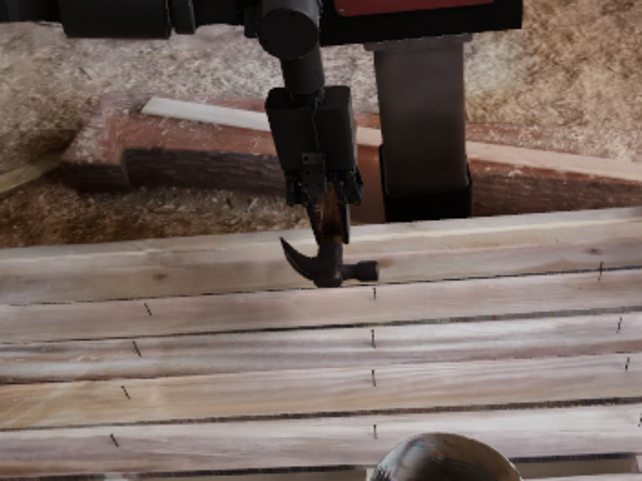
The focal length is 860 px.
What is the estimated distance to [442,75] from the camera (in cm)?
132.2

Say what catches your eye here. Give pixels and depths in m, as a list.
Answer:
- pale wooden plank [617, 381]: 1.080 m

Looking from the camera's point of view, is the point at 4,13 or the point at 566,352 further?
the point at 566,352

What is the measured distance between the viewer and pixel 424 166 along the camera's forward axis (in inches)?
57.10

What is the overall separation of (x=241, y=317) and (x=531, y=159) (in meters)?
1.364

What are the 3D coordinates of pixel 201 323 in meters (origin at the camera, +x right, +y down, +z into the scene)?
(-0.164, 0.114, 1.251)

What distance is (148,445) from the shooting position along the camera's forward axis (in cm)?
111.9

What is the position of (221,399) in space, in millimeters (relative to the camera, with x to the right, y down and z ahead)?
(-124, 203, 1151)

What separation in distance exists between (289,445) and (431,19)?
2.059ft

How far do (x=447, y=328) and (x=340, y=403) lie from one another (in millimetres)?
182

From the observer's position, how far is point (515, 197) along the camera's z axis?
238.9 cm

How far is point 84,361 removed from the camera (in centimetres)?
123.3

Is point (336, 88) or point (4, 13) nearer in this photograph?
point (4, 13)

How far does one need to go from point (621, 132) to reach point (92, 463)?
183.8 cm

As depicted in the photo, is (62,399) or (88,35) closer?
(88,35)

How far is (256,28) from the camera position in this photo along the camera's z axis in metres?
0.827

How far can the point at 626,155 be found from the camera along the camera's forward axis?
7.679 feet

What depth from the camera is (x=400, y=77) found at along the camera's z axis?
1.325 m
